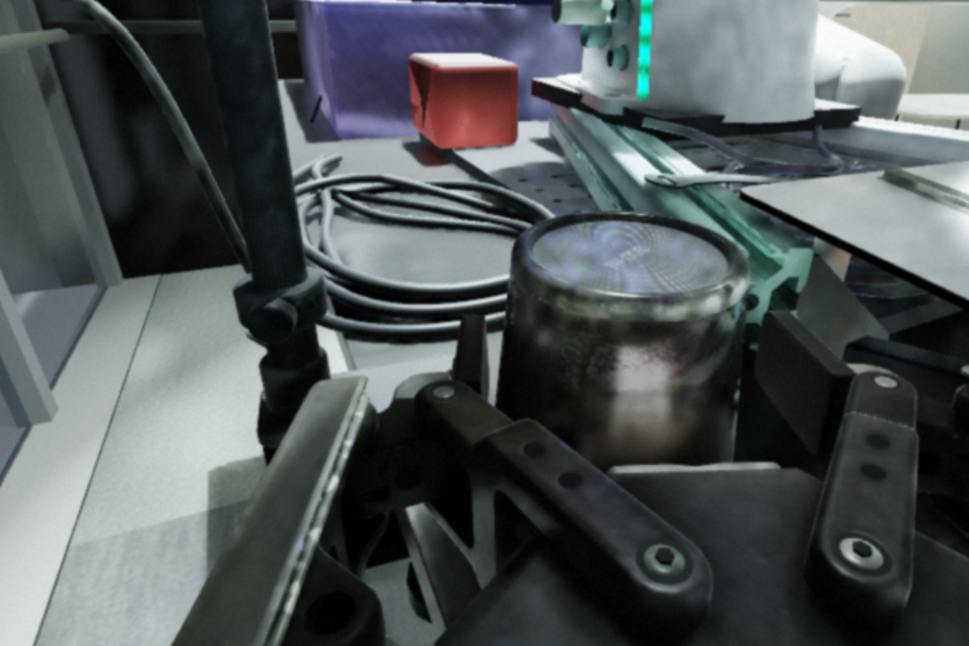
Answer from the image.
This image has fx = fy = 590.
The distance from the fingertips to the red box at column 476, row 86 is 360 mm.
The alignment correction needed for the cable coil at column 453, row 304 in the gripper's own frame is 56 mm to the left and 20 mm down.
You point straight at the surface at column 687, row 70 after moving 82 mm to the right and 64 mm up.
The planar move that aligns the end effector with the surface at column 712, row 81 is 96 mm to the right and 57 mm up.
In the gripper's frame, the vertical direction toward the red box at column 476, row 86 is up.
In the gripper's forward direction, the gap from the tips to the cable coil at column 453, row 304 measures 67 mm.
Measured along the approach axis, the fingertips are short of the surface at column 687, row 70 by 240 mm.
